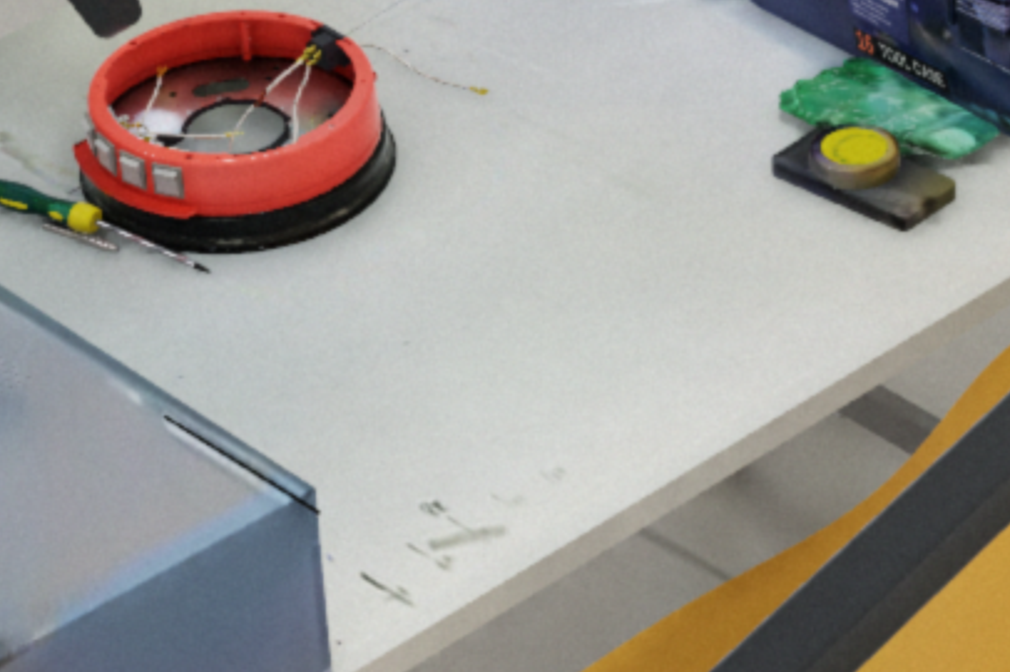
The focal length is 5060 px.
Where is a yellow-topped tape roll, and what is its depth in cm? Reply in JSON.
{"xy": [857, 158], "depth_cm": 372.3}
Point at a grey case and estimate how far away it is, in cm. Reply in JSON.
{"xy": [18, 613], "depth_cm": 312.9}
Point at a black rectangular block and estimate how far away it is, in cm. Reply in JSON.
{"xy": [889, 205], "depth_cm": 370.1}
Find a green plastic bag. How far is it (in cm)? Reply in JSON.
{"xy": [906, 105], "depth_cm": 377.9}
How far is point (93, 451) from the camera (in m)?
3.27
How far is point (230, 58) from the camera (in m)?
3.89
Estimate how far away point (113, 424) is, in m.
3.29
